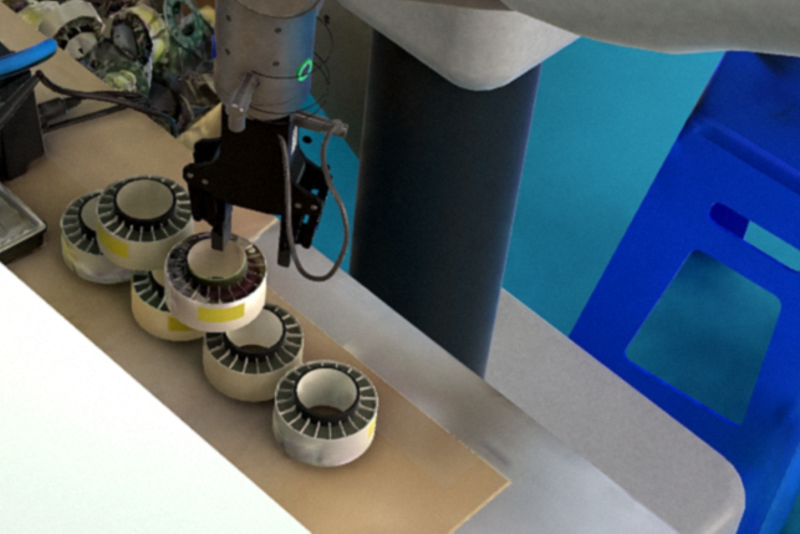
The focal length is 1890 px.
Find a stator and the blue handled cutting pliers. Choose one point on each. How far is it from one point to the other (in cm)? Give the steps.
Stator: at (309, 426), depth ≈ 120.5 cm
Blue handled cutting pliers: at (8, 66), depth ≈ 132.8 cm
Offset in the image plane ≈ 32.2 cm
Depth offset = 132.8 - 120.5 = 12.3 cm
Distance = √(offset in the image plane² + depth offset²) = √(32.2² + 12.3²) = 34.5 cm
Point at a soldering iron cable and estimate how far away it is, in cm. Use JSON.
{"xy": [97, 95], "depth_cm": 137.0}
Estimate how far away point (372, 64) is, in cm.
141.0
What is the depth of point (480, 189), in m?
1.44
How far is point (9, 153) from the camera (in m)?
1.37
